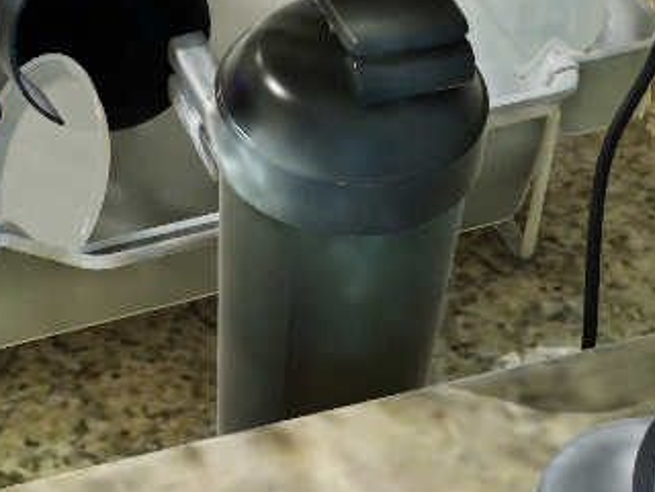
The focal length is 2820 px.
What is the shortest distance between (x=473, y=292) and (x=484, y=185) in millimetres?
47

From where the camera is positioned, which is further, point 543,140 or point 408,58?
point 543,140

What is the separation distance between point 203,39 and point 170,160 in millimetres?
83

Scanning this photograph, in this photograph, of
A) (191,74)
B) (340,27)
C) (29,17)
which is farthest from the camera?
(29,17)

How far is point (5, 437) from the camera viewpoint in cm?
104.9

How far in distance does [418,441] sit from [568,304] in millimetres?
235

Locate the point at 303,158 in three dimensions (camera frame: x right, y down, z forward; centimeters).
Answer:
(-0.7, -2.7, 88.4)

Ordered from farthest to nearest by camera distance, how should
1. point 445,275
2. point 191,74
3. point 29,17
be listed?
point 29,17, point 191,74, point 445,275

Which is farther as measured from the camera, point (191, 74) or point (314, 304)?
point (191, 74)

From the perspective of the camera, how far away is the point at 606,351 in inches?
37.02

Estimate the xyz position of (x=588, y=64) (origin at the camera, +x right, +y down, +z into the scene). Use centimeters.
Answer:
(10.0, -7.0, 108.8)

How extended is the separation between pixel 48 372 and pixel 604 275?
230mm

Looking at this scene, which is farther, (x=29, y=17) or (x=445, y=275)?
(x=29, y=17)

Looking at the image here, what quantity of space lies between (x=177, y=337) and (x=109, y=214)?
5.7 cm

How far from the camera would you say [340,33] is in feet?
2.89

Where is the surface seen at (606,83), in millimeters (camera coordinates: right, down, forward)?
(109, -63, 1104)

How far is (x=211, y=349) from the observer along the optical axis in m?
1.09

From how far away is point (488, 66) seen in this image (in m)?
1.15

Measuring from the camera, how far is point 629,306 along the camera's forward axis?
112.6 centimetres

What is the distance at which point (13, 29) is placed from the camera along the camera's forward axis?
1.04 metres

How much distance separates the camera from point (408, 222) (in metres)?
0.90

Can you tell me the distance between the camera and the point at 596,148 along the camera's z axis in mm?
1195

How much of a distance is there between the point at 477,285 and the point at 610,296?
2.09 inches
